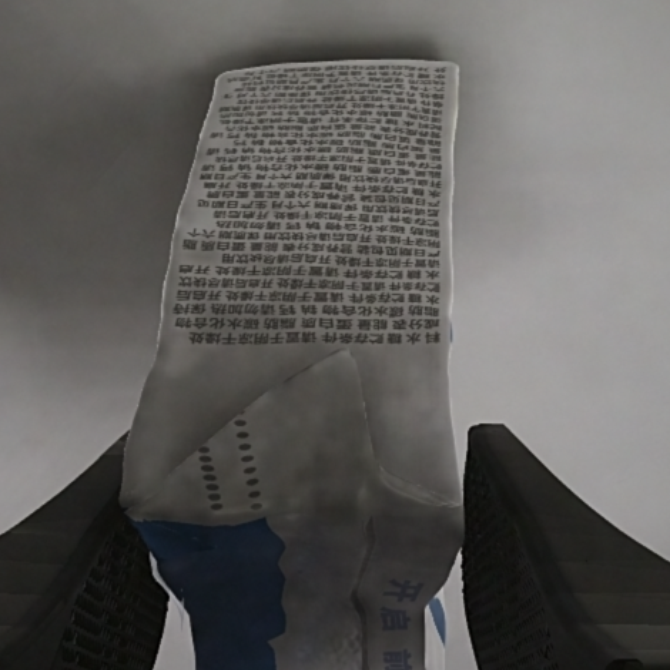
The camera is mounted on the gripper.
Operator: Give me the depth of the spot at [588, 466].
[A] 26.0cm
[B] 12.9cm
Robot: [A]
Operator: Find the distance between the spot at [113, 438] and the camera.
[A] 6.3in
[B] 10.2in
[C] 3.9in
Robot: [B]
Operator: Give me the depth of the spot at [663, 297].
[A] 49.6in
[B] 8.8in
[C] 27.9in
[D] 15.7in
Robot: [B]
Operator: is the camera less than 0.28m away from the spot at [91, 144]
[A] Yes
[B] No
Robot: [A]
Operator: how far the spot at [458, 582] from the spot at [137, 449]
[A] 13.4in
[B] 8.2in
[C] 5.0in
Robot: [B]
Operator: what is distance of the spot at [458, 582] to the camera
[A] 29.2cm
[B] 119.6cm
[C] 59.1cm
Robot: [A]
